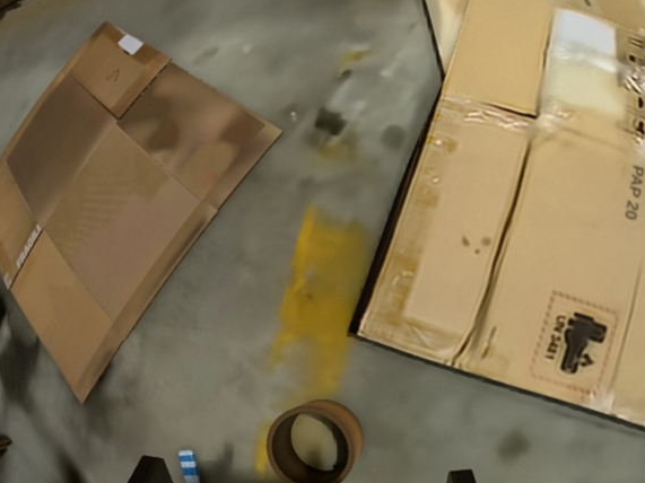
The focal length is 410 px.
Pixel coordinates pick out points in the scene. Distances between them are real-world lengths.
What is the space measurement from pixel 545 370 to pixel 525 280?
96 millimetres

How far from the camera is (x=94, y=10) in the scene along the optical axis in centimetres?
76.3

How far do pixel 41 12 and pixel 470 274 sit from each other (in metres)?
1.297

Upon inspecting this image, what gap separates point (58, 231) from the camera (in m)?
0.561

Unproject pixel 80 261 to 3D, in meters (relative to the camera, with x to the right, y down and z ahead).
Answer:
(-0.364, 0.028, 0.541)

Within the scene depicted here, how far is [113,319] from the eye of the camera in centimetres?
51.1

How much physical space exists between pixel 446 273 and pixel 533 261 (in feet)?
0.310

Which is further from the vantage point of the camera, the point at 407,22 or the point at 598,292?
the point at 407,22

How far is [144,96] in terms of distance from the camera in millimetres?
581

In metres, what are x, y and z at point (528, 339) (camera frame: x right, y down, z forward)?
(0.206, 0.099, 0.368)

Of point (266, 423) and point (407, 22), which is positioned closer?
point (266, 423)

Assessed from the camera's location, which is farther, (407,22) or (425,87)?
(407,22)

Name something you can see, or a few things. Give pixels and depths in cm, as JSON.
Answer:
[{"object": "flattened cardboard sheet", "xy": [545, 269], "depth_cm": 37.9}, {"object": "utility knife", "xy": [193, 477], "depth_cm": 42.4}, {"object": "brown cardboard box", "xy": [76, 219], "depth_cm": 55.8}]

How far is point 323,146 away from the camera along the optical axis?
501 mm

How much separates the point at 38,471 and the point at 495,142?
2.748 ft

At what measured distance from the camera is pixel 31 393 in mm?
530

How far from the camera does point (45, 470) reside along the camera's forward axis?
0.490 metres

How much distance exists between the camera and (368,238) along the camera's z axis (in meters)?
0.456
